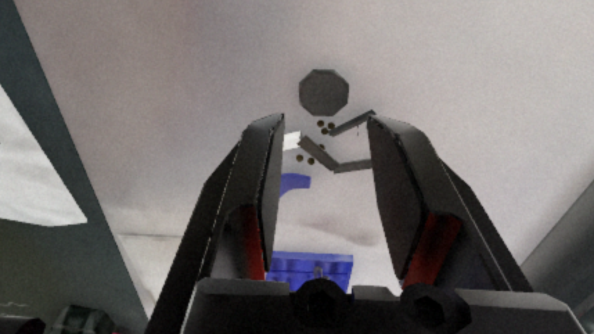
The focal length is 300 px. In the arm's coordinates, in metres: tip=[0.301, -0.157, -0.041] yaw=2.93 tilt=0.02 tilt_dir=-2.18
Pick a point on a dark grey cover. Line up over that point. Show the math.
Dark grey cover: at (323, 90)
Where the gripper would land: (322, 94)
Gap right in the image ≈ 0.000 m
Gap up in the image ≈ 0.001 m
Image right, in the arm's axes = (cos(yaw), sin(yaw)) = (cos(2.93), sin(2.93)) = (-0.978, 0.210)
Image up, in the arm's axes = (-sin(yaw), cos(yaw)) = (-0.210, -0.978)
Move = gap right · image right + gap up · image up = 0.000 · (-0.978, 0.210) + 0.001 · (-0.210, -0.978) = (0.000, -0.001) m
Target = tip + move = (0.301, -0.157) + (0.000, -0.001) = (0.301, -0.158) m
Distance to move = √(0.000² + (-0.001)²) = 0.001 m
Lined up before moving (within 0.02 m)? 0.001 < 0.02, so yes
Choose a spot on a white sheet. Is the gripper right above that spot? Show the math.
White sheet: at (22, 197)
Where the gripper would land: (322, 94)
Gap right in the image ≈ -0.174 m
Gap up in the image ≈ -0.070 m
Image right, in the arm's axes = (cos(yaw), sin(yaw)) = (cos(2.93), sin(2.93)) = (-0.978, 0.210)
Image up, in the arm's axes = (-sin(yaw), cos(yaw)) = (-0.210, -0.978)
Move = gap right · image right + gap up · image up = -0.174 · (-0.978, 0.210) + (-0.070) · (-0.210, -0.978) = (0.185, 0.032) m
Target = tip + move = (0.301, -0.157) + (0.185, 0.032) = (0.486, -0.125) m
Distance to move = √(0.185² + 0.032²) = 0.188 m
Lined up (within 0.02 m)? 0.188 ≥ 0.02, so no
